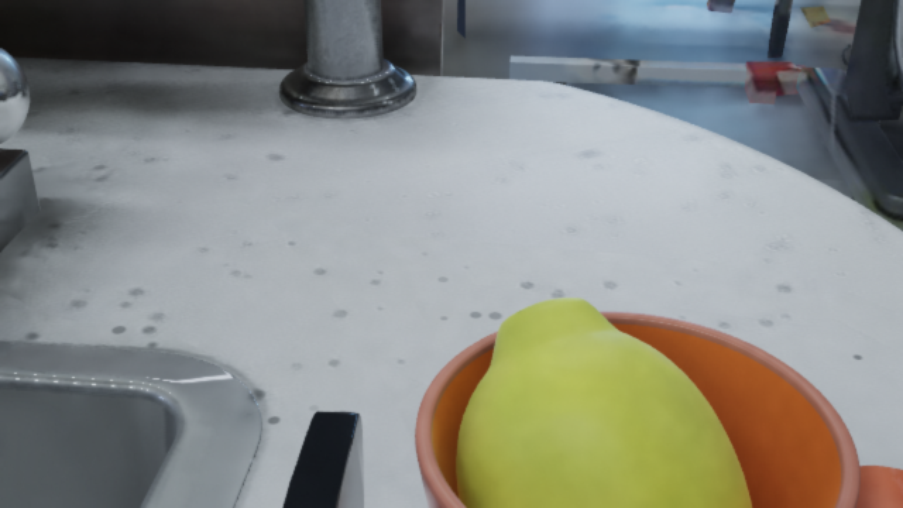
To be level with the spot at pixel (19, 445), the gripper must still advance 4.8 centimeters.
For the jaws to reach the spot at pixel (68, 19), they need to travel 16.8 centimeters left, 3.9 centimeters up and 23.2 centimeters forward.
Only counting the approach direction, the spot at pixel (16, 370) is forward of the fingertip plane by 4.9 centimeters.
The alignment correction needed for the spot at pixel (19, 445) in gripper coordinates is 12.1 centimeters left and 3.0 centimeters down.
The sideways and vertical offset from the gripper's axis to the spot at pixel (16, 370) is 12.0 centimeters left and 1.4 centimeters down.
